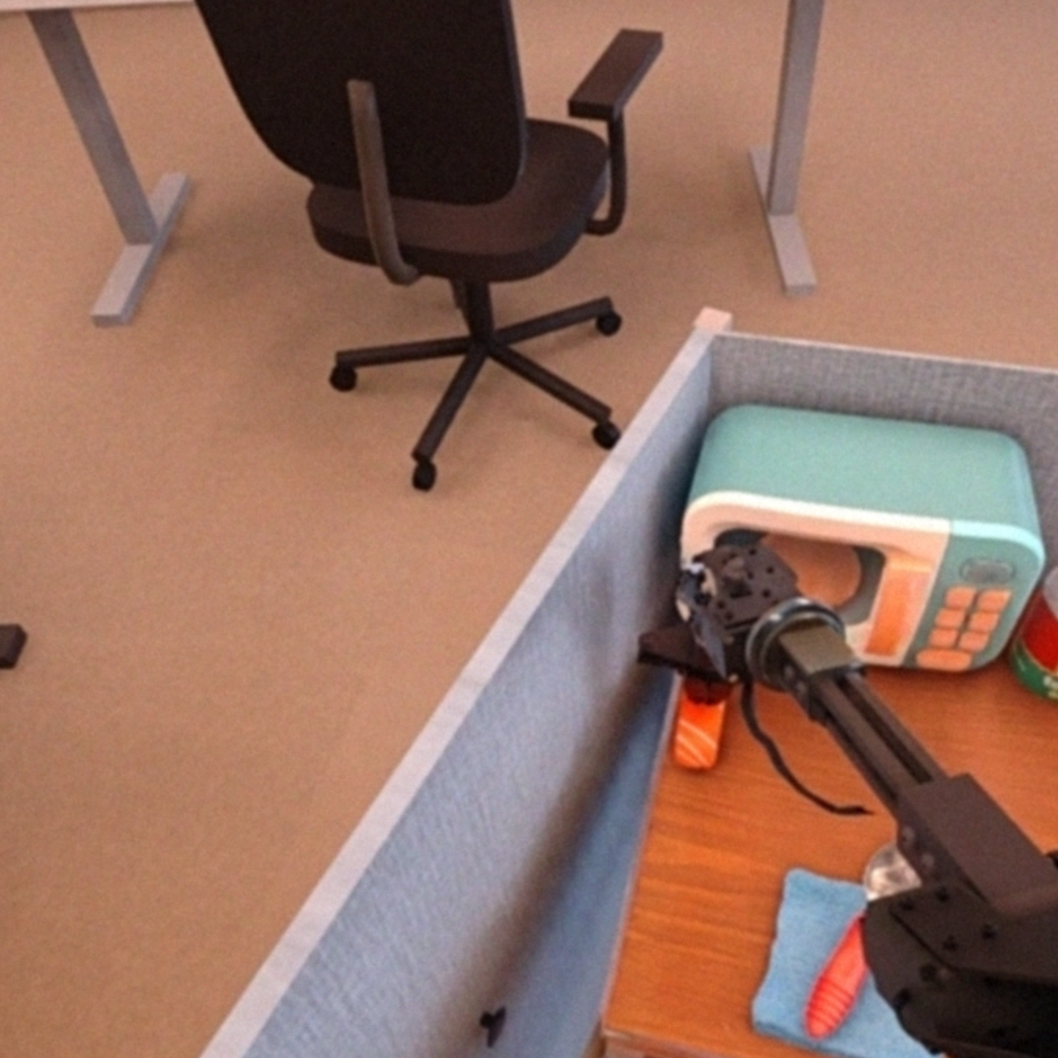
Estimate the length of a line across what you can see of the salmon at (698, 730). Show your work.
Actual size ≈ 4.3 cm
Edge pixels: (692, 766), (703, 703)
Size in the image = √((703 − 692)² + (766 − 703)²) = 64 px
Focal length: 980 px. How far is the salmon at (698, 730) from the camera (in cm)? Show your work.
Depth = focal length × actual size ÷ size in the image = 980 × 4.3 ÷ 64 = 65.8 cm
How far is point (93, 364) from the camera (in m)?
2.186
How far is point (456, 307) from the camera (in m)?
2.248
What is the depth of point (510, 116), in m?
1.321
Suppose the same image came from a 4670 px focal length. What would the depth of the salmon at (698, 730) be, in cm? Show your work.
Depth = focal length × actual size ÷ size in the image = 4670 × 4.3 ÷ 64 = 313.8 cm
